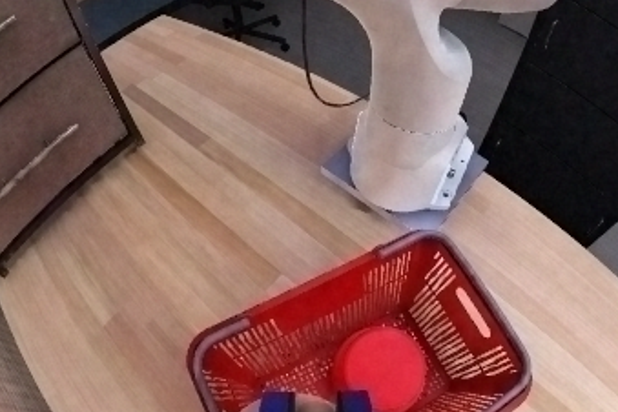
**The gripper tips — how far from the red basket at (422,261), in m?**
0.280 meters

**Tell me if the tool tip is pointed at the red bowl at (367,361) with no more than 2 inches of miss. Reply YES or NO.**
NO

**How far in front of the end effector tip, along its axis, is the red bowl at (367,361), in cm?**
24.3 centimeters

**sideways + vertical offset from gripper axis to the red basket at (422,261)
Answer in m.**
0.117 meters to the right / 0.024 meters up

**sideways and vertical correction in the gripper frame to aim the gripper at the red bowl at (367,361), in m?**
0.057 meters to the right / 0.087 meters down

